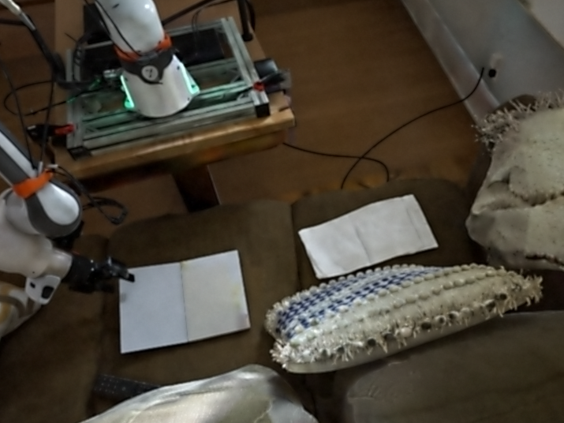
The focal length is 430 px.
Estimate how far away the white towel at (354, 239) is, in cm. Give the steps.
Real size ≈ 34.8 cm
Edge pixels: (307, 253), (425, 219)
Size in pixels = √((425 − 307)² + (253 − 219)²) = 123 px
Distance from the camera = focal length × real size ÷ size in pixels = 430 × 34.8 ÷ 123 = 121.7 cm
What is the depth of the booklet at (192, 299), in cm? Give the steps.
Real size ≈ 31.1 cm
Edge pixels: (120, 312), (244, 291)
Size in pixels = √((244 − 120)² + (312 − 291)²) = 126 px
Distance from the camera = focal length × real size ÷ size in pixels = 430 × 31.1 ÷ 126 = 106.1 cm
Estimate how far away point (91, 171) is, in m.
1.068
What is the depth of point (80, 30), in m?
1.408
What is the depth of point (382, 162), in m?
2.017
